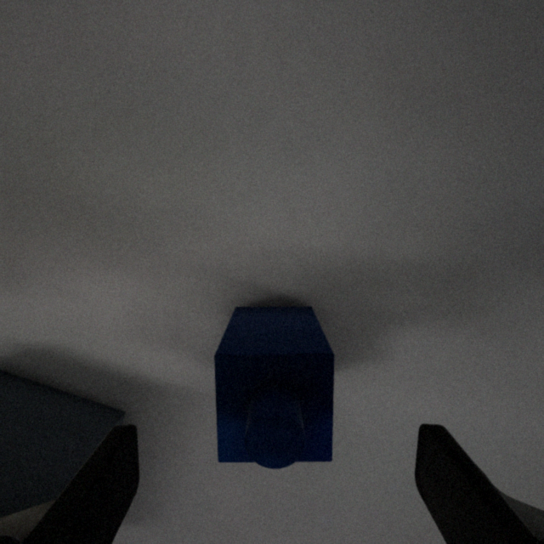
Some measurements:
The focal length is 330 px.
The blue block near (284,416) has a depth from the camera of 10.5cm.
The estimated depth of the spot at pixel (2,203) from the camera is 18.2cm.
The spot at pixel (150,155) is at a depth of 17.8cm.
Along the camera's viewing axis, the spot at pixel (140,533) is 21.3cm out.
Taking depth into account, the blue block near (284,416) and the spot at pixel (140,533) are 18.6cm apart.
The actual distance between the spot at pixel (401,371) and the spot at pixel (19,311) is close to 22.7cm.
